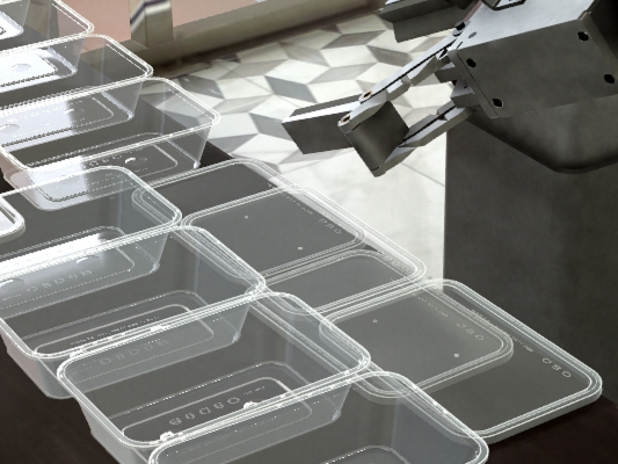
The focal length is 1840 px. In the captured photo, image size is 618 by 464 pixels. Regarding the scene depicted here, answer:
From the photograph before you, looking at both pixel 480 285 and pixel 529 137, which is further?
pixel 480 285

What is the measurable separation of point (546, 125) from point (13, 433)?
467 mm

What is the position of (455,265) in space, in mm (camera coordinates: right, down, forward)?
(119, 27, 1498)

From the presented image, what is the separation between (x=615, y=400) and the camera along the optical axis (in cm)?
146.7

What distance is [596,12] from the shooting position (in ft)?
2.56

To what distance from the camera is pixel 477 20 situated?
0.84 metres

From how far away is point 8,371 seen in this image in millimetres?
1198

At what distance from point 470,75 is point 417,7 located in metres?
0.12

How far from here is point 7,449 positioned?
112.0 cm

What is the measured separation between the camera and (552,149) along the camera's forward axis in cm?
135.8

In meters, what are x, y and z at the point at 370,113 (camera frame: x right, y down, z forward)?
(0.028, -0.055, 0.848)

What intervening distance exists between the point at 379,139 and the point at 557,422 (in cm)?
34.3

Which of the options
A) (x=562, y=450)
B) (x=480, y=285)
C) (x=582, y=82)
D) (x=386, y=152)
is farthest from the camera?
(x=480, y=285)

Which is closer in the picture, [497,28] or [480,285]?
[497,28]

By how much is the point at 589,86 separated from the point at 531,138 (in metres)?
0.58

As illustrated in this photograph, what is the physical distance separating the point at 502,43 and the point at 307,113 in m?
0.13

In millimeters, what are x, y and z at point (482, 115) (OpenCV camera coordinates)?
(134, -90, 1423)

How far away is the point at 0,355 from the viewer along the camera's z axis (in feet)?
3.99

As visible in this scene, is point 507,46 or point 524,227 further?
point 524,227

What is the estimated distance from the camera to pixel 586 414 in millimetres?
1144

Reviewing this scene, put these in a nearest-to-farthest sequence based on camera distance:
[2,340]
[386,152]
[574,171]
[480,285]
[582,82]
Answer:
[582,82], [386,152], [2,340], [574,171], [480,285]

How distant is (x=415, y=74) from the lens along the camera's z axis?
2.774ft

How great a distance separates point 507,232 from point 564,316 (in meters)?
0.08
